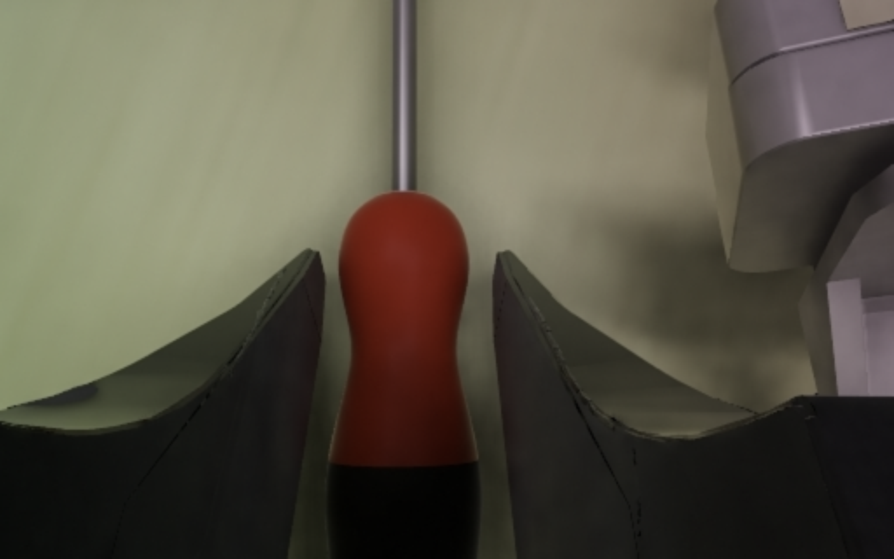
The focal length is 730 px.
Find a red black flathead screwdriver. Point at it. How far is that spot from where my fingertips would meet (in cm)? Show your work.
Where the fingertips would meet: at (406, 243), depth ≈ 14.3 cm
Red black flathead screwdriver: at (419, 264), depth ≈ 13.4 cm
Forward = object depth − fingertip depth = 13.4 − 14.3 = -0.9 cm
Right of the fingertips ≈ 0.3 cm
Down from the fingertips ≈ 0.4 cm
Straight-line distance = √(forward² + right² + down²) = √((-0.9)² + 0.3² + 0.4²) = 1.0 cm
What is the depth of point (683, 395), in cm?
7.8
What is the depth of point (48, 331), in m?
0.156
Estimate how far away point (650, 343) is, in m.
0.160
